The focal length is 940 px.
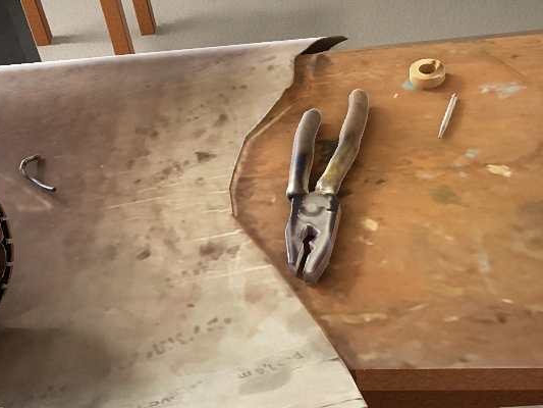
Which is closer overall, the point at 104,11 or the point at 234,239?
the point at 234,239

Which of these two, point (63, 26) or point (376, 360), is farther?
point (63, 26)

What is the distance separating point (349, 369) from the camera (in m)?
0.564

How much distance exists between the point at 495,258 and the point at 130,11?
1816mm

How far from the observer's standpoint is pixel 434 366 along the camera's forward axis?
1.832 feet

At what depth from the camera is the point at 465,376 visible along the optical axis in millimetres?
561

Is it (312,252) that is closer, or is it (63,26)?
(312,252)

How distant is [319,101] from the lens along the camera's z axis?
75.2cm

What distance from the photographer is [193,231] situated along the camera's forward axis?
2.172 ft

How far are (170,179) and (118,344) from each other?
6.11 inches

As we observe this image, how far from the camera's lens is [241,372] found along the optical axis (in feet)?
1.843

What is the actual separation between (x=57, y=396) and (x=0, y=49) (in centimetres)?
57.8

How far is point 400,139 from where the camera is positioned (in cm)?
70.8

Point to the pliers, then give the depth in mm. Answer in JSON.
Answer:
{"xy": [319, 217], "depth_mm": 641}

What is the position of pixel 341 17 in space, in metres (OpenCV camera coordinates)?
(0.161, -0.426, 2.155)

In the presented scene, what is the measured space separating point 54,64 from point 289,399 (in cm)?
43.9

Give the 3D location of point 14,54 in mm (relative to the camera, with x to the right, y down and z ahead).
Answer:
(-286, -166, 1038)

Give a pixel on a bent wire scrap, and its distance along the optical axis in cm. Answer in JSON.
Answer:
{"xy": [53, 190], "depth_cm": 69.9}

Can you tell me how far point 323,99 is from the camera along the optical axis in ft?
2.471
